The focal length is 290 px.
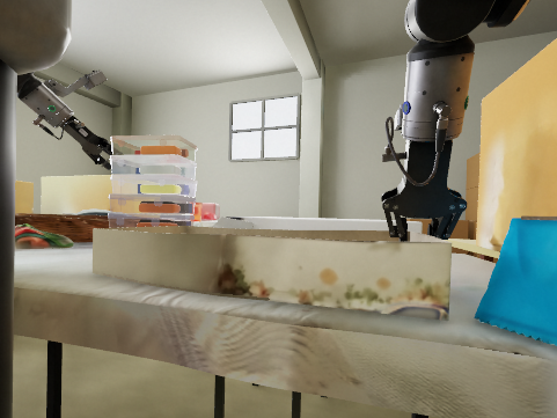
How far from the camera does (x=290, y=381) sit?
0.799 ft

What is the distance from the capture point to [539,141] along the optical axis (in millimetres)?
529

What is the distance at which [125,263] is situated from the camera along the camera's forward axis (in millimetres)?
361

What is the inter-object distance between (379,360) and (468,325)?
0.272 ft

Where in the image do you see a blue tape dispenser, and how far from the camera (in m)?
(552,262), 0.225 m

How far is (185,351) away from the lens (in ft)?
0.897

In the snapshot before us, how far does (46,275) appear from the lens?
375 millimetres

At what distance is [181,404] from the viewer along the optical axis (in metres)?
1.131

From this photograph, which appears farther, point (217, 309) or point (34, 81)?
point (34, 81)

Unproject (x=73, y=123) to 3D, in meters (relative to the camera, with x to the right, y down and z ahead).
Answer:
(-0.468, -0.191, 0.649)

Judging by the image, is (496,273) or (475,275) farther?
(475,275)

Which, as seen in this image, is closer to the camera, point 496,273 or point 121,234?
point 496,273

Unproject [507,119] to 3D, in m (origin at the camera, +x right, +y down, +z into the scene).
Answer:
(0.468, -0.180, 0.631)

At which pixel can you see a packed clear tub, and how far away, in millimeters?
[184, 151], 629 millimeters

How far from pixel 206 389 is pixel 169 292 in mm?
1174

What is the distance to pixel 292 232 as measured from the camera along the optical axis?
1.634 ft

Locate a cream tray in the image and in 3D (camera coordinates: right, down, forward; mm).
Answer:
[306,261], at (26, 53, 287)

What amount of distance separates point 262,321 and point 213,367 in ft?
0.223

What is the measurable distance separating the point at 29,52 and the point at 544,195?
0.696 metres

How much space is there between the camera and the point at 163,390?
1214mm
